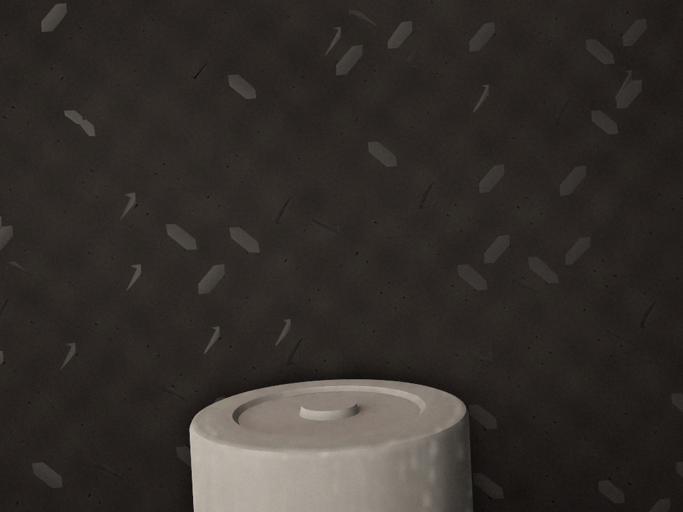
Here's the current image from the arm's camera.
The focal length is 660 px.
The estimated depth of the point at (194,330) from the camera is 0.110m.
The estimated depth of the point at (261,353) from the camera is 0.111m.
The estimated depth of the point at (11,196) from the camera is 0.109m.
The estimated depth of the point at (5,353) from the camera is 0.110m.
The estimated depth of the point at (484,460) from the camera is 0.112m.
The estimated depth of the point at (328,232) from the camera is 0.110m.
